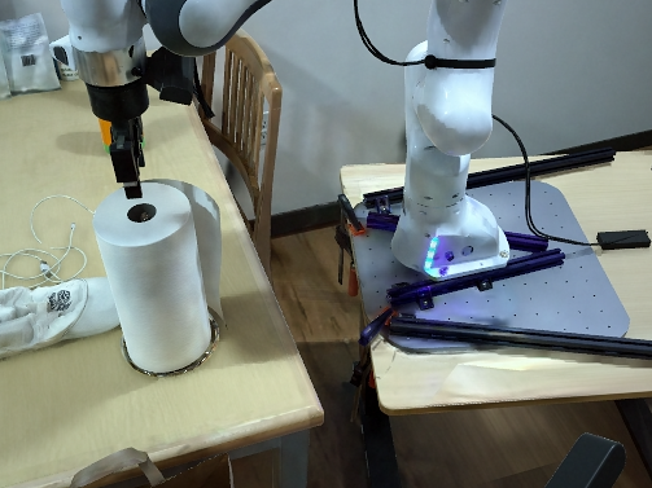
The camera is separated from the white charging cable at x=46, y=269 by 1.44 metres.
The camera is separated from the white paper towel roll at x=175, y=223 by 1.11 metres.
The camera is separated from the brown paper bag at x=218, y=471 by 1.11 metres.
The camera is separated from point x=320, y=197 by 2.72 metres.
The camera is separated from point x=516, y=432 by 2.11 metres.
